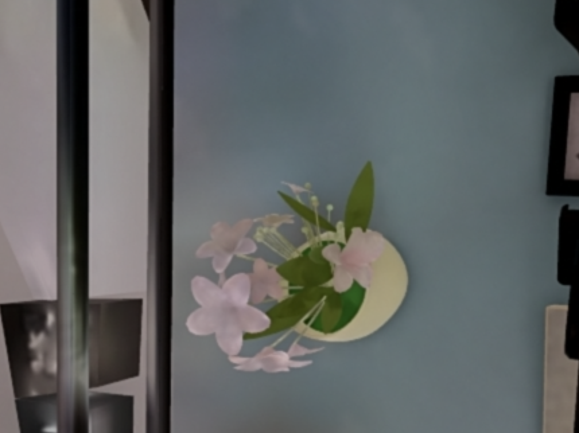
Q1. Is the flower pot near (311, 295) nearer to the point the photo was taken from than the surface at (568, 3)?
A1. No

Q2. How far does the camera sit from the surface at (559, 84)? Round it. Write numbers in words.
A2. Twenty-five inches

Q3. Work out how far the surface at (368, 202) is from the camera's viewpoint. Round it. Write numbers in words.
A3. Twenty-four inches

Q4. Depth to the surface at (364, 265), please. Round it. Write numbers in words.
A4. Twenty-five inches

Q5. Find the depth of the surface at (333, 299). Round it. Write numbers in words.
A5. Twenty-six inches

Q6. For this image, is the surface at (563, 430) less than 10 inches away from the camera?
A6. No

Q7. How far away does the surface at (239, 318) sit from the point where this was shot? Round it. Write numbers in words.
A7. Twenty-four inches

